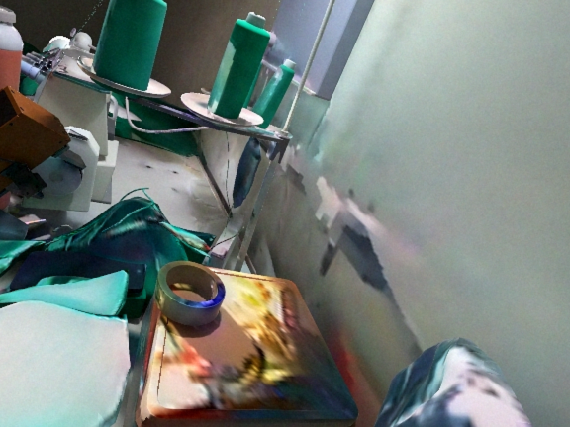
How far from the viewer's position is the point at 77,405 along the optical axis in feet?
0.73

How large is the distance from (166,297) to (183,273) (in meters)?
0.06

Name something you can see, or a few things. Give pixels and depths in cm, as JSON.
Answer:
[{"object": "thread stand", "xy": [250, 122], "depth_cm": 49.2}, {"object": "green fabric strip", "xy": [3, 257], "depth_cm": 43.5}]

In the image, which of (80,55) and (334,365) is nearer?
(334,365)

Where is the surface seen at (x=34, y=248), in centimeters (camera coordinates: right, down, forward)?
(-35.4, 5.0, 47.0)

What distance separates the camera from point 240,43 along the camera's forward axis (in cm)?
42.8

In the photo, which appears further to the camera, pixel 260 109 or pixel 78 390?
pixel 260 109

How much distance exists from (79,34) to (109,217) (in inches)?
17.14

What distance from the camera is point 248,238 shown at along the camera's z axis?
0.59 meters

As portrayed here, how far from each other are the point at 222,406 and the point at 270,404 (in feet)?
0.15

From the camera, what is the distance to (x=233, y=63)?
1.439ft

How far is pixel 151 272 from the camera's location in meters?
0.47

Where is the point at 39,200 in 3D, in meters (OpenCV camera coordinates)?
(-0.418, -0.023, 0.566)

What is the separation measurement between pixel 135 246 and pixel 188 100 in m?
0.22

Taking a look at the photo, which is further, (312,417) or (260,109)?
(260,109)

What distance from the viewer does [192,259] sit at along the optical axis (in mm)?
603

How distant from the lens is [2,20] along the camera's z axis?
1.372 ft

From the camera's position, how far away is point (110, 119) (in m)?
0.78
